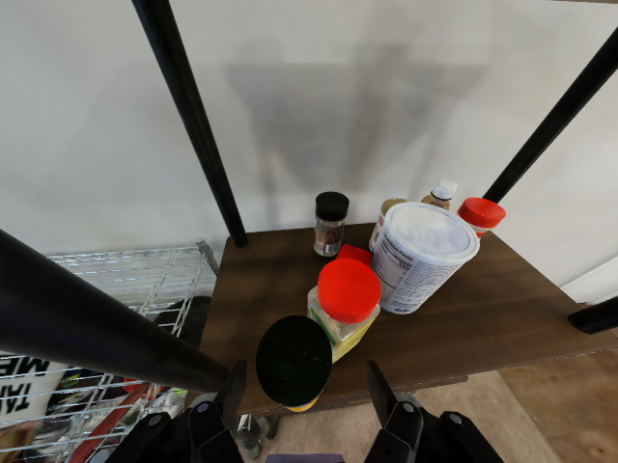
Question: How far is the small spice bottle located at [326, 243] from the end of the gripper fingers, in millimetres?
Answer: Close to 210 millimetres.

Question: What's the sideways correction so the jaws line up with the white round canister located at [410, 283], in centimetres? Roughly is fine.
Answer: Maybe 13 centimetres right.

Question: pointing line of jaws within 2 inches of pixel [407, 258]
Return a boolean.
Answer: False

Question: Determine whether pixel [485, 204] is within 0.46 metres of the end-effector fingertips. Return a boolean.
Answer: True

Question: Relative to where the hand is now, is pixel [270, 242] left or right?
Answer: Easy: left.

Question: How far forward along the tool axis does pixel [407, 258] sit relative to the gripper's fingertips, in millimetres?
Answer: Close to 57 millimetres.

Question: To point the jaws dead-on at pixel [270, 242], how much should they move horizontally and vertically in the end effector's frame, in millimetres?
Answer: It's 80 millimetres left and 97 millimetres up in the gripper's frame.

